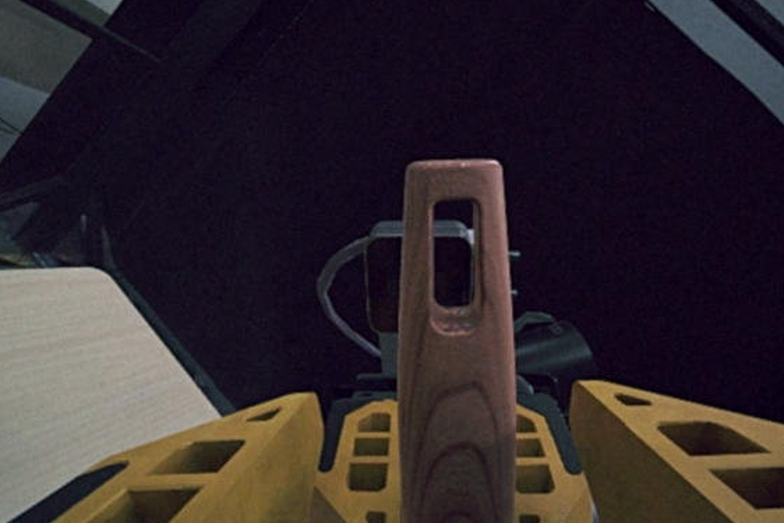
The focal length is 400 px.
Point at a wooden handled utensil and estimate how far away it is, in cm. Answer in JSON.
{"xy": [433, 353], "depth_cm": 6.8}
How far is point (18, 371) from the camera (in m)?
0.44
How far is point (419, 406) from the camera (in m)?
0.07
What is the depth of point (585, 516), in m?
0.10
